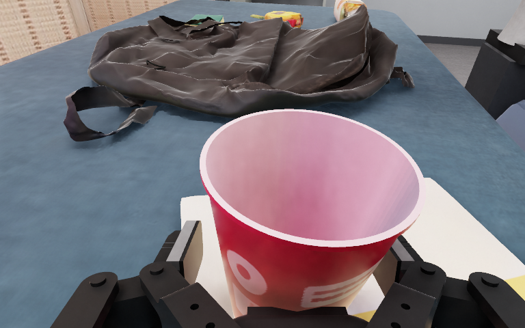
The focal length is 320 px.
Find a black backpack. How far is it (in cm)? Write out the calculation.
Location: (242, 74)
Edge pixels: (95, 82), (391, 40)
Apparent size = √((391 - 95)² + (82 - 40)²) = 299 px
Physical size ≈ 41.1 cm
Depth = focal length · physical size / apparent size = 320 · 41.1 / 299 = 44.0 cm
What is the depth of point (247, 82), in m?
0.39
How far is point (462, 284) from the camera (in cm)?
11.5
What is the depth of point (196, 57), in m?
0.49
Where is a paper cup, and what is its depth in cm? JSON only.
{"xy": [297, 199], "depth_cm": 16.4}
